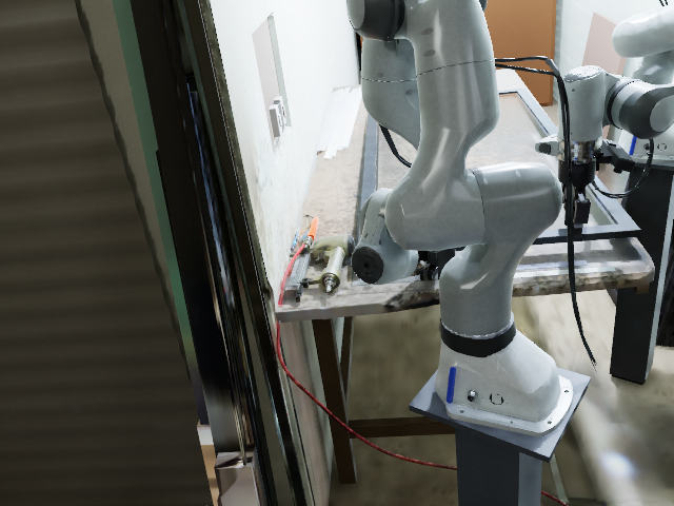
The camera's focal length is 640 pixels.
<question>Distance between the white strip near (350, 129) and the spot at pixel (528, 191) please
Give it in meters. Leave out the unit.</question>
<answer>1.58</answer>
<question>Distance between the spot at pixel (568, 331) and the spot at pixel (322, 93) please
Give it in meters. Leave out the unit.</question>
<answer>1.34</answer>
<question>Distance between the spot at pixel (302, 219) and the spot at pixel (65, 438) please
Give it in meters. Leave out the unit.</question>
<answer>0.91</answer>
<question>Distance between the spot at pixel (257, 206) and the spot at pixel (416, 326) please
Give it in meters. Leave out the unit.</question>
<answer>1.46</answer>
<question>Give the depth of the white strip near (350, 129) relative to the camera. Give it in meters. Leave out the unit.</question>
<answer>2.39</answer>
<question>please estimate depth for the spot at pixel (65, 438)
Give it in meters. Leave out the unit.</question>
<answer>1.80</answer>
<question>Compare the depth of the spot at pixel (257, 206) and the spot at pixel (528, 191); which is closer to the camera?</question>
<answer>spot at pixel (528, 191)</answer>
<question>What distance is the spot at pixel (302, 219) from the camera at, in meters? Leave out the unit.</question>
<answer>1.77</answer>
